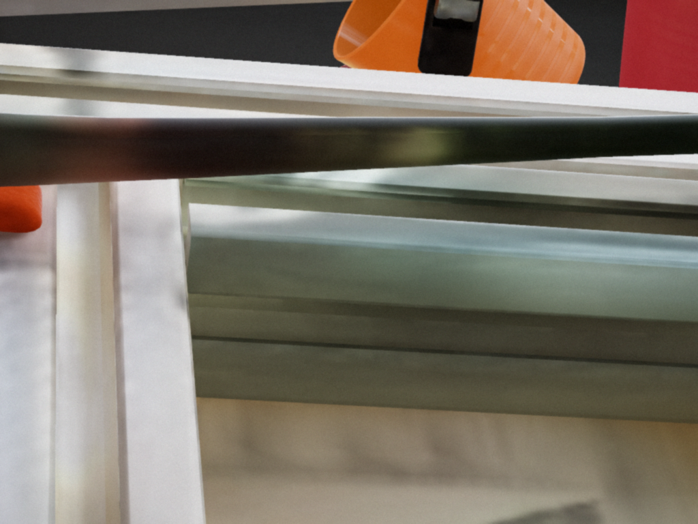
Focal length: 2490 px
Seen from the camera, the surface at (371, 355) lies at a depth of 466 mm.
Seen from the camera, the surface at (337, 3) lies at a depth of 1293 mm.
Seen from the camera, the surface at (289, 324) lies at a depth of 471 mm.
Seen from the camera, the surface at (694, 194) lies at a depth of 489 mm.
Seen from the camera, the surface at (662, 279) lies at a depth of 464 mm.
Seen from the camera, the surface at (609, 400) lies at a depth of 477 mm.
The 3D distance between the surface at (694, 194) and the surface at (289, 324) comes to 85 mm.
